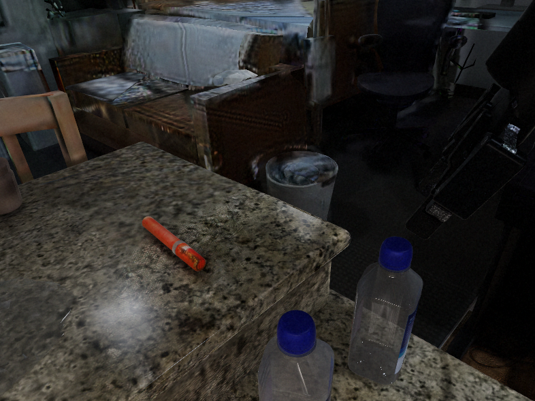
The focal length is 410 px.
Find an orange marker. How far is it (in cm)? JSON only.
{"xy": [173, 243], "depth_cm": 48.9}
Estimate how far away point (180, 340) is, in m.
0.39
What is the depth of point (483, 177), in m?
0.26
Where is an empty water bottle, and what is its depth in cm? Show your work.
Position in the image: (388, 297)
Edges: (353, 312), (412, 327)
Size in the image = √((412 − 353)² + (327 − 312)²) = 61 px
Physical size ≈ 6.2 cm
Depth = focal length × physical size ÷ size in the image = 410 × 6.2 ÷ 61 = 41.7 cm
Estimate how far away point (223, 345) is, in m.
0.43
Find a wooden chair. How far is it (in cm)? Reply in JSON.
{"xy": [57, 107], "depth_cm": 77.0}
